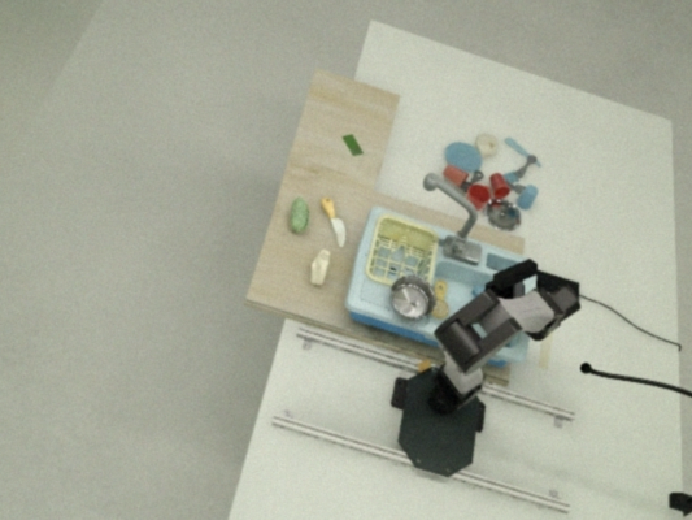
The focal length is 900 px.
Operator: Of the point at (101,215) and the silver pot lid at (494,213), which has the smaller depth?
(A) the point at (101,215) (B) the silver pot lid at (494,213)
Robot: (B) the silver pot lid at (494,213)
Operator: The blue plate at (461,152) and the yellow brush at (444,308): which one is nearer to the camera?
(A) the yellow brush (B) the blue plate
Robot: (A) the yellow brush
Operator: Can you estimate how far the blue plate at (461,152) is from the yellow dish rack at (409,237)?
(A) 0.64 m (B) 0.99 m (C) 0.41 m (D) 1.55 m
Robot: (C) 0.41 m
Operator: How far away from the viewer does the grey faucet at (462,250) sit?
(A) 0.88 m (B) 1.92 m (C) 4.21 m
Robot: (B) 1.92 m
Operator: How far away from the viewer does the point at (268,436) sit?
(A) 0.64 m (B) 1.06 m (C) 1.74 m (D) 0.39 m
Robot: (C) 1.74 m
